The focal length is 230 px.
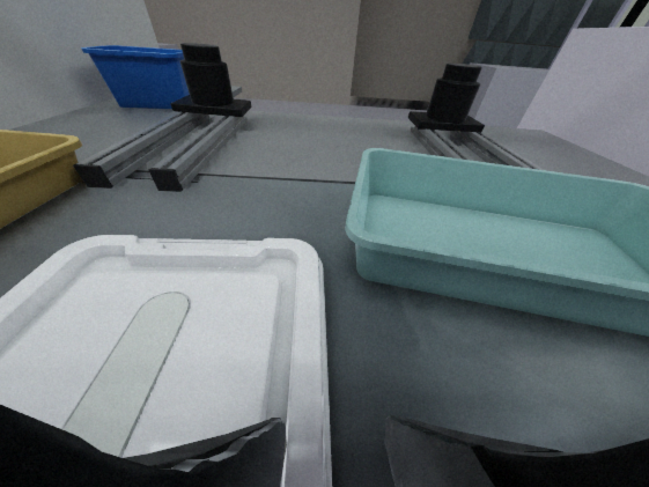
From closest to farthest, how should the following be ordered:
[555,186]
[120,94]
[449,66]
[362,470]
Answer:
1. [362,470]
2. [555,186]
3. [449,66]
4. [120,94]

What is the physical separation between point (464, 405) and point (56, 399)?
22.6 centimetres

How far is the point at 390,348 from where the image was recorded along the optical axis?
168mm

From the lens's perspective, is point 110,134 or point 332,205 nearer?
point 332,205

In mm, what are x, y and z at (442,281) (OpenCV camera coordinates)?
(96, 31, 187)

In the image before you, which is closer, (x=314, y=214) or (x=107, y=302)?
(x=107, y=302)

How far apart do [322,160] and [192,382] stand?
1.208 feet

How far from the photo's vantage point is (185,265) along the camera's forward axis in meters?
0.200

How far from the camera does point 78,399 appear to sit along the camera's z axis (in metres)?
0.121

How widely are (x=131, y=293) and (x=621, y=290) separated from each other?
0.326m

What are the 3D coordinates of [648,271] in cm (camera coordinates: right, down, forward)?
(33.6, 2.8, 23.5)

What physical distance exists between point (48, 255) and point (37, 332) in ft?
0.373

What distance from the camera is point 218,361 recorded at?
0.138 metres

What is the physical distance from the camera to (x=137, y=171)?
350 millimetres

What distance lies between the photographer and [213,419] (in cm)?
11.8

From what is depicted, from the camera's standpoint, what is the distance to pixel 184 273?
0.185 meters

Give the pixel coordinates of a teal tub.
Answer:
[498, 216]

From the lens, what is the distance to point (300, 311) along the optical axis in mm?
160
